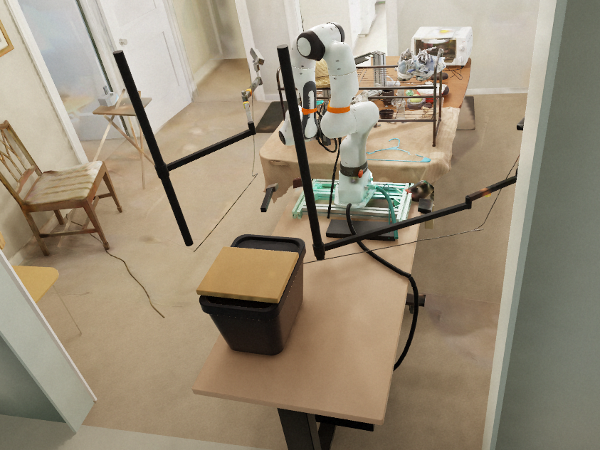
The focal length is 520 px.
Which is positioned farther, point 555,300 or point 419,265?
point 419,265

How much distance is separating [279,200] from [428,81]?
133.9 cm

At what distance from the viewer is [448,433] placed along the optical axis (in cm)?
219.5

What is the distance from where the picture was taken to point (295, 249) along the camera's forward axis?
1.773 meters

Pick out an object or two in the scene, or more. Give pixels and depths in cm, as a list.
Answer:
- dark shoe rack (433, 87): 247.1 cm
- chair (81, 189): 346.4 cm
- tub (254, 327): 161.3 cm
- light brown rectangular slab (277, 266): 166.7 cm

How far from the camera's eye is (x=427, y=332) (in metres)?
2.654

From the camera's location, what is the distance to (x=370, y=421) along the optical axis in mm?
1477

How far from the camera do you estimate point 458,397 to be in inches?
91.55

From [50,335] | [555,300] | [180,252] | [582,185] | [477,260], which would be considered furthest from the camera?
[180,252]

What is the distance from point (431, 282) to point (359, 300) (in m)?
1.212

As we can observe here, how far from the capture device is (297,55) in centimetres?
213.0

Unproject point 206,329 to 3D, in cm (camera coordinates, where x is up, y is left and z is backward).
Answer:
(-57.7, 51.9, -290.8)

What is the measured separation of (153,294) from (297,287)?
5.569ft

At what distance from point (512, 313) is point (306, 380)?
647 millimetres

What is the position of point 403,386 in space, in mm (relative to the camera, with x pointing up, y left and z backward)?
(-757, -484, -2418)

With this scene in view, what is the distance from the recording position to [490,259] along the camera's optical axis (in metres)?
3.024

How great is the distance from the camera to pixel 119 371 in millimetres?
2755

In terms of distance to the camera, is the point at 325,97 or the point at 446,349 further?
the point at 325,97
